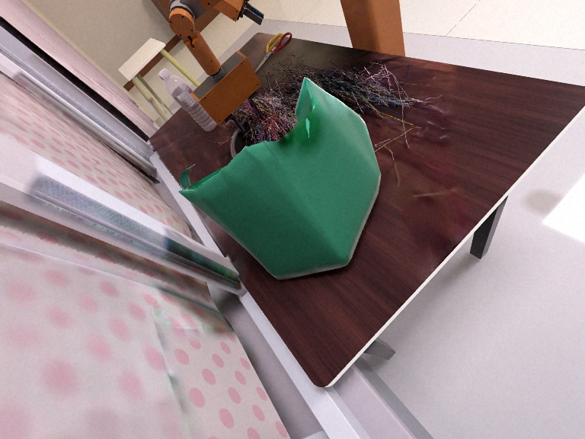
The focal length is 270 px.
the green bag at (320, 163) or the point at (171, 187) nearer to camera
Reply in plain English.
The closer one is the green bag at (320, 163).

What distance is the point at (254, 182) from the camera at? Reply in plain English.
Roughly 36.9 cm from the viewpoint.

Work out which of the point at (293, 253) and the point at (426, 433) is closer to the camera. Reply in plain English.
The nearer one is the point at (293, 253).

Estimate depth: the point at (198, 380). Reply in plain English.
The depth is 34.1 cm.

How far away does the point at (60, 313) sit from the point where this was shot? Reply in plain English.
26.5 cm, roughly.

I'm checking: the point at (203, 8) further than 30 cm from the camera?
yes

